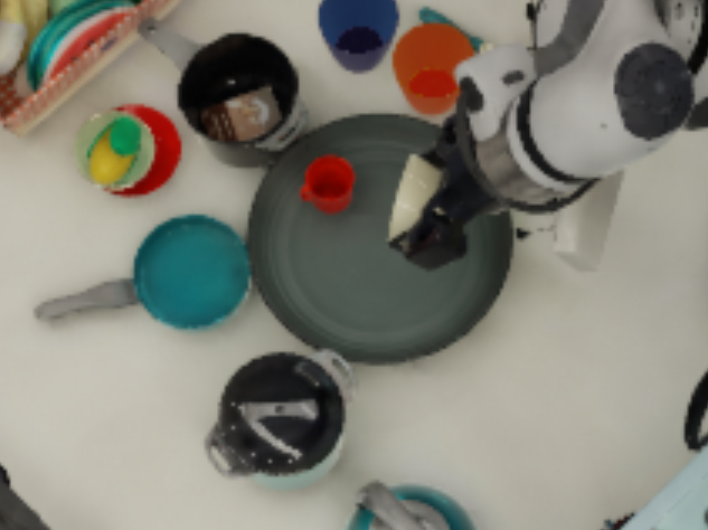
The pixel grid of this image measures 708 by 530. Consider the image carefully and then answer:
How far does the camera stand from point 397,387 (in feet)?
5.813

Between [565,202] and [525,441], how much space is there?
33.5 centimetres

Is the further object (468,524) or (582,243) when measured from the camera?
(468,524)

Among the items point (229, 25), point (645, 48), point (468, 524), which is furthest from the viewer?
point (229, 25)

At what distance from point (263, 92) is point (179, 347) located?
0.869 feet

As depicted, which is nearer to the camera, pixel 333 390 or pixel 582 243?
pixel 582 243

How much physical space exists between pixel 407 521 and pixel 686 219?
42.8cm

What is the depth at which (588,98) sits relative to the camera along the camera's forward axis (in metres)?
1.398

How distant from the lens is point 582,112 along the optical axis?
140.4 cm

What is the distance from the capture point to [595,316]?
1.788 m

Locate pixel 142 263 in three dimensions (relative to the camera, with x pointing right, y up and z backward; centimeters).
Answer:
(-20.4, 0.1, -181.1)

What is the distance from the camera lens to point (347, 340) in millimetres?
1777

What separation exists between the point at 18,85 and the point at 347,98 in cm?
32.5

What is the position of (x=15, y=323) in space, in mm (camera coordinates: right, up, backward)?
(-327, -57, -1798)

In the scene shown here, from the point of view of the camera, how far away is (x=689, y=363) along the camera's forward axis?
1773 millimetres

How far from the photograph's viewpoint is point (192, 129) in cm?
177.5

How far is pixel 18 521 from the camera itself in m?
1.326
